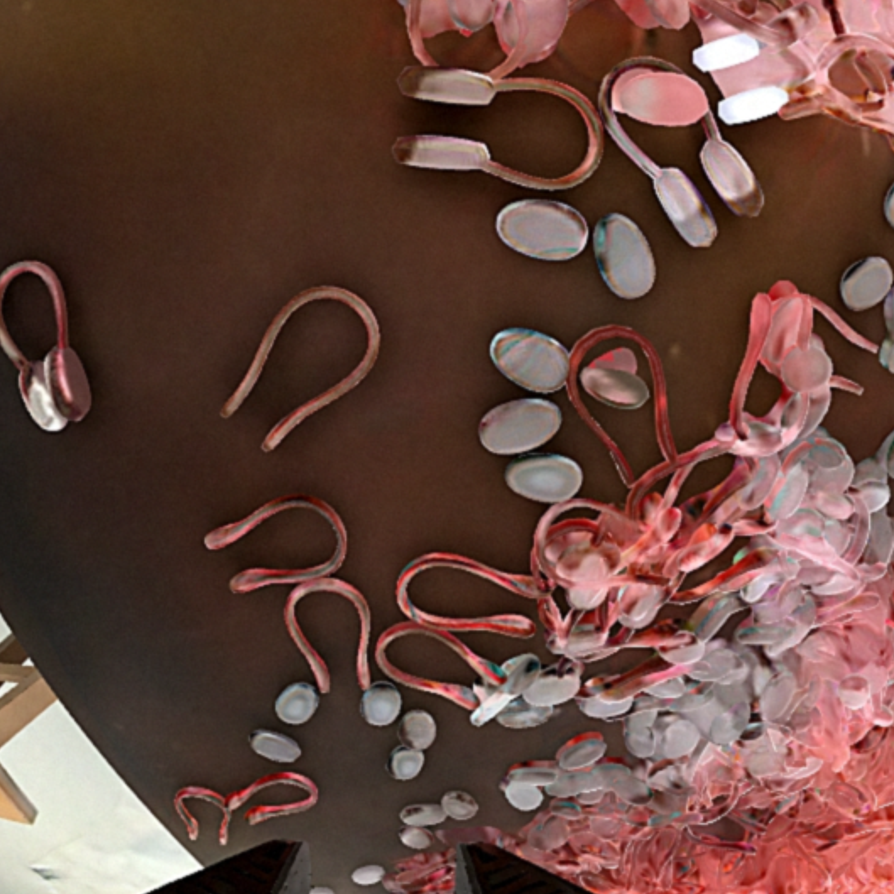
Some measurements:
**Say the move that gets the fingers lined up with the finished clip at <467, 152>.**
right 14 mm and up 114 mm

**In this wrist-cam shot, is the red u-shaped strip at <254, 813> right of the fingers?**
no

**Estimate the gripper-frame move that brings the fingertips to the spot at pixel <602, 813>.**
right 79 mm, down 75 mm and forward 103 mm

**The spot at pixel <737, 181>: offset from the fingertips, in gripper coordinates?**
right 67 mm, up 116 mm and forward 22 mm

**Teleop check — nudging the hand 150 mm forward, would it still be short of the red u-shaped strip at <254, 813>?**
no

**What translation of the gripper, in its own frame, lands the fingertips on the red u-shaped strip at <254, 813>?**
left 55 mm, down 78 mm and forward 110 mm

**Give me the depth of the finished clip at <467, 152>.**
about 86 mm

